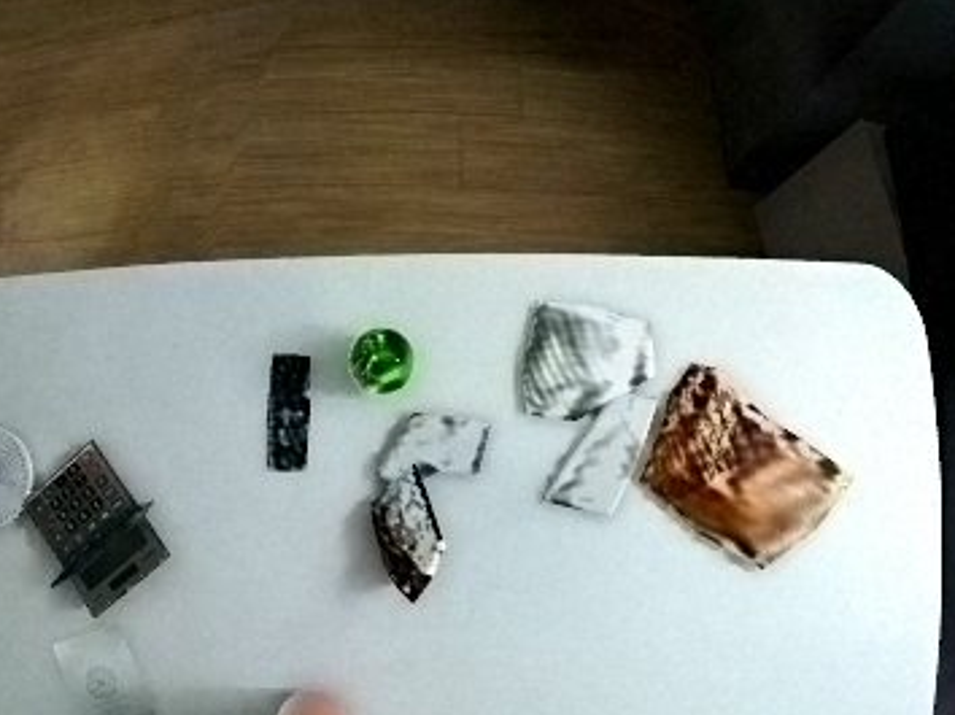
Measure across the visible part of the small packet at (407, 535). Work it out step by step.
Real size ≈ 9.8 cm
Edges: (391, 485), (425, 587)
Apparent size = √((425 − 391)² + (587 − 485)²) = 108 px
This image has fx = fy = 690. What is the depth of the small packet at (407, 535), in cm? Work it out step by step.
Distance from the camera = focal length × real size ÷ apparent size = 690 × 9.8 ÷ 108 = 62.6 cm
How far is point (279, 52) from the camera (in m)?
1.51
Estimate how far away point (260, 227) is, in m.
1.44
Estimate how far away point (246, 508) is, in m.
0.64
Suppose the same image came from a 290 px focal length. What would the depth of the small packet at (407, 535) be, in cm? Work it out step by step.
Distance from the camera = focal length × real size ÷ apparent size = 290 × 9.8 ÷ 108 = 26.3 cm
